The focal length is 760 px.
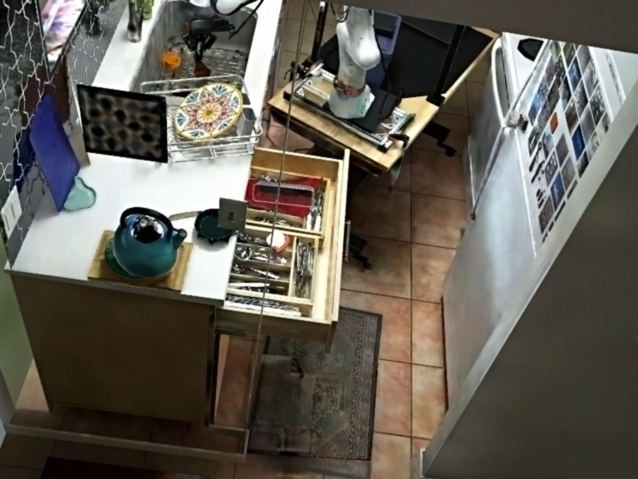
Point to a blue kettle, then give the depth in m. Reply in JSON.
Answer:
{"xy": [136, 261], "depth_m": 2.203}

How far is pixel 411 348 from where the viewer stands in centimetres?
339.9

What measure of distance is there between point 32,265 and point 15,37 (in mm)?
675

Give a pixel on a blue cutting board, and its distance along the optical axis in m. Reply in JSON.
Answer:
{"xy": [49, 150], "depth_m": 2.356}

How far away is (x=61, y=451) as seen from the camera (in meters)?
2.880

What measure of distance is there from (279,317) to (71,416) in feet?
3.651

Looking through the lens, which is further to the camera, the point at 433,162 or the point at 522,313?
the point at 433,162

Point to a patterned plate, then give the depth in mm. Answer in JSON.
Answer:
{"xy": [196, 116], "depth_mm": 2731}

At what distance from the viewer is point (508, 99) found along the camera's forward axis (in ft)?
10.945

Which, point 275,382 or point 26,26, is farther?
point 275,382

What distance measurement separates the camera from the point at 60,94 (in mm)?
2495

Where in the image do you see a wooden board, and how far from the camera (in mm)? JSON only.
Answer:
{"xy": [100, 259], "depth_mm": 2329}

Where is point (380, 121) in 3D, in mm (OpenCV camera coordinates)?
(261, -496, 3191)

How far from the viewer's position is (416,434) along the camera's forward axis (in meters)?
3.128

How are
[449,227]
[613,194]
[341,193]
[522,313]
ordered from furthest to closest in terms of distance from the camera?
[449,227]
[341,193]
[522,313]
[613,194]

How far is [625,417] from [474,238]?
93.3cm

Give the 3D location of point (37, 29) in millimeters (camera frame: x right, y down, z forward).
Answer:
(-819, -611, 2201)

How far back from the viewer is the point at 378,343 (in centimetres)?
338.5

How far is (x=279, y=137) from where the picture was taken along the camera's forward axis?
164.25 inches

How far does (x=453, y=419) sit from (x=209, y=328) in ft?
2.987

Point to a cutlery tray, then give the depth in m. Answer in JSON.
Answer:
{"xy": [290, 259], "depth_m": 2.687}

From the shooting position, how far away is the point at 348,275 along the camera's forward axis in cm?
361.6
